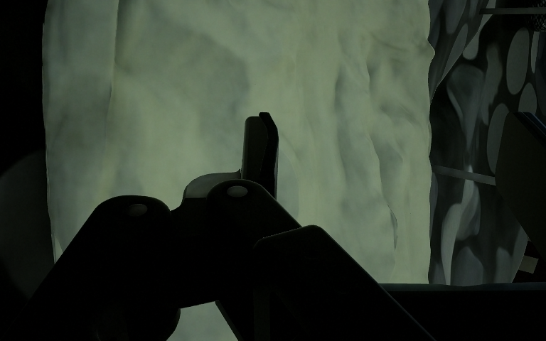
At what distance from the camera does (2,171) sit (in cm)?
24.1

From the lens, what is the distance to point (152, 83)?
238 mm

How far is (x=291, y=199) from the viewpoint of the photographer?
0.907ft

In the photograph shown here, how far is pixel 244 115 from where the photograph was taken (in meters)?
0.260

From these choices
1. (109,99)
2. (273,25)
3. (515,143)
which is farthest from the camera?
(273,25)

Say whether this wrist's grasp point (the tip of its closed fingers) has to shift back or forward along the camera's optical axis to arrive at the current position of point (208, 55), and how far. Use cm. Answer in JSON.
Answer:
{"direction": "forward", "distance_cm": 6.7}

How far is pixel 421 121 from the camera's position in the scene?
0.397 metres

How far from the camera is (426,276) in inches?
16.24

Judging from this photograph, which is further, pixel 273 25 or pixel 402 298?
pixel 273 25

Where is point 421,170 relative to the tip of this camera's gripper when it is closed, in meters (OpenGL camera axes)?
(0.064, -0.008, -0.225)

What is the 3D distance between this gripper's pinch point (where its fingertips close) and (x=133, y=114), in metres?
0.104

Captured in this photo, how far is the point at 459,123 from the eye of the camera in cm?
64.2

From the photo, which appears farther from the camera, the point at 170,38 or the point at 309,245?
the point at 170,38

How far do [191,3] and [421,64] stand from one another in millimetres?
189

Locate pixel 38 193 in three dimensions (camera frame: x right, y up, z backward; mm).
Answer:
(-93, -9, -251)

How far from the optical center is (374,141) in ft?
1.185

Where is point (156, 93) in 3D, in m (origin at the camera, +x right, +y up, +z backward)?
(-0.044, 0.029, -0.241)

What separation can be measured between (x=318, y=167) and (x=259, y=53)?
0.292 feet

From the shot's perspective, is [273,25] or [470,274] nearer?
[273,25]

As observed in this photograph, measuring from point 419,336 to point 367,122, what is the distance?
274 millimetres

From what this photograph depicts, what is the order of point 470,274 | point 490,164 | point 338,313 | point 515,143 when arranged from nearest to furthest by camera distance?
1. point 338,313
2. point 515,143
3. point 470,274
4. point 490,164

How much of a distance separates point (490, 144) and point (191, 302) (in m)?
0.696

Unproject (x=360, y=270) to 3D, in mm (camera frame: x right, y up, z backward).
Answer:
(13, -15, -92)

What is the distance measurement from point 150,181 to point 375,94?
0.172m

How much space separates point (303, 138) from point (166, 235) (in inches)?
7.64

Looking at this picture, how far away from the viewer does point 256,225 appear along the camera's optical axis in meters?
0.111

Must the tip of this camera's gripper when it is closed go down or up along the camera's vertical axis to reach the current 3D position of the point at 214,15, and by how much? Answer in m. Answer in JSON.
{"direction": "up", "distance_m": 0.049}
